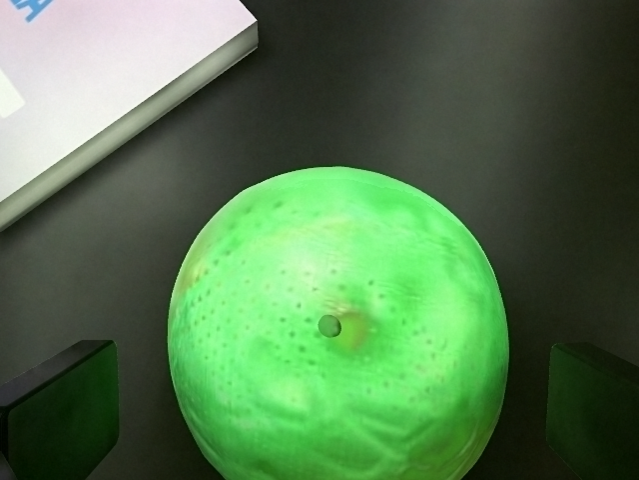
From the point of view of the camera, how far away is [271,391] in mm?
89

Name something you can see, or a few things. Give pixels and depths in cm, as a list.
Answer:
- green fruit [336,272]: 8.9 cm

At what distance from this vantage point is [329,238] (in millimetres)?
91

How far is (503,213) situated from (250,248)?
0.10m

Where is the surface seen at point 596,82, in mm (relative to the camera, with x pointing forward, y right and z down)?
(184, 98, -56)

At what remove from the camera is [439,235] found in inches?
3.77

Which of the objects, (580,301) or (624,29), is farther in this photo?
(624,29)

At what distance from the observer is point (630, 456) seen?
0.08 m

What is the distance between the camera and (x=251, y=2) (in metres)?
0.19

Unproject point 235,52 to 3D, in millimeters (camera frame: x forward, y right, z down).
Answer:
(179, -29, -64)

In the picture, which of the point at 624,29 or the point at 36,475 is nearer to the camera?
the point at 36,475

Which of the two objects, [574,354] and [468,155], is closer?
[574,354]

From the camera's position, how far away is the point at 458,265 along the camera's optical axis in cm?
9.4

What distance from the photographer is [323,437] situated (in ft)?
0.29

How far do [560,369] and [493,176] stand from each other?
88 mm

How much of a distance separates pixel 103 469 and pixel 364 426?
96 millimetres

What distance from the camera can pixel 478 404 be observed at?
0.09m

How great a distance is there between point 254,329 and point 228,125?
105 millimetres
